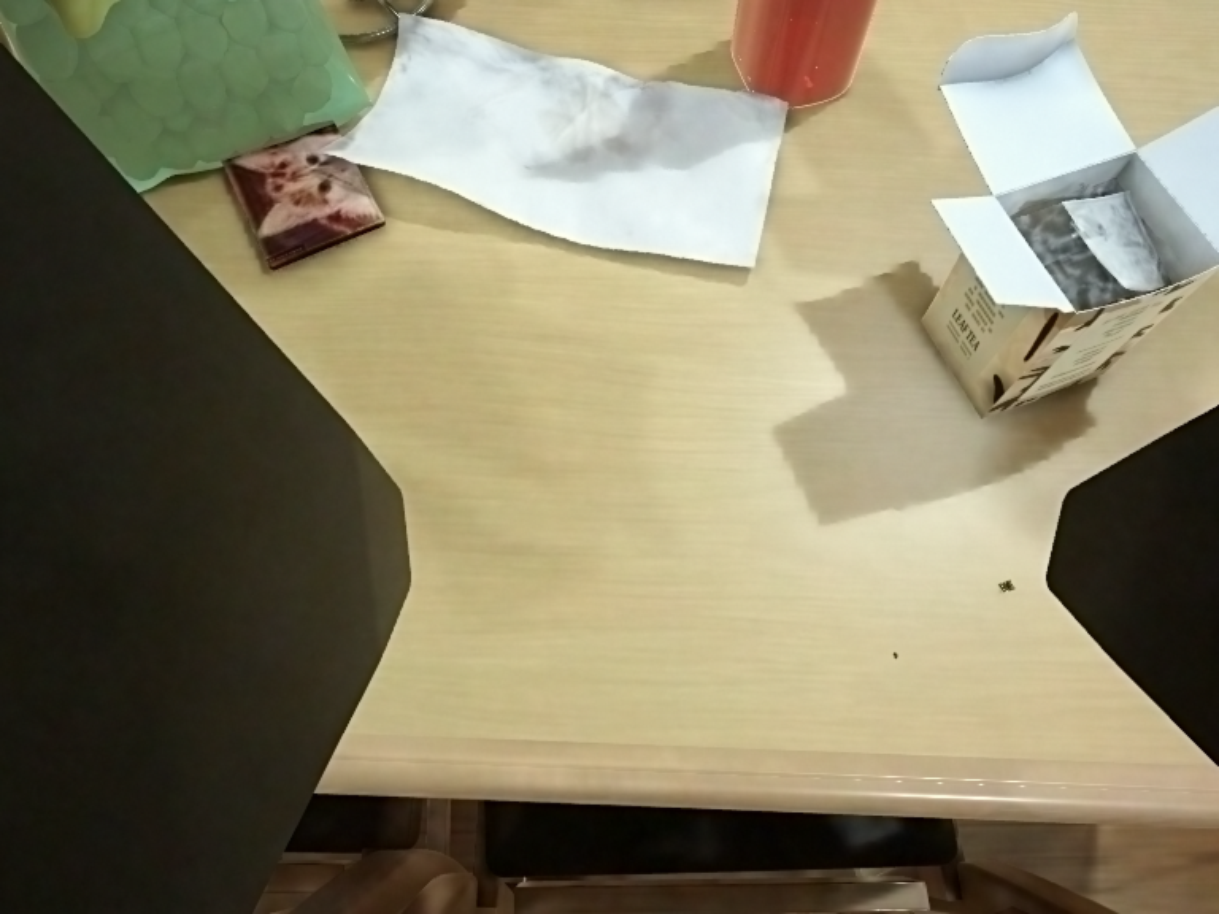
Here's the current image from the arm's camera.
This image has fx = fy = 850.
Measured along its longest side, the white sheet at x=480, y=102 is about 26.5 cm.
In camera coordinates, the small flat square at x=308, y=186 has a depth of 53.2 cm.
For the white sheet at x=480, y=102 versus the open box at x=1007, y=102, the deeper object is the white sheet.
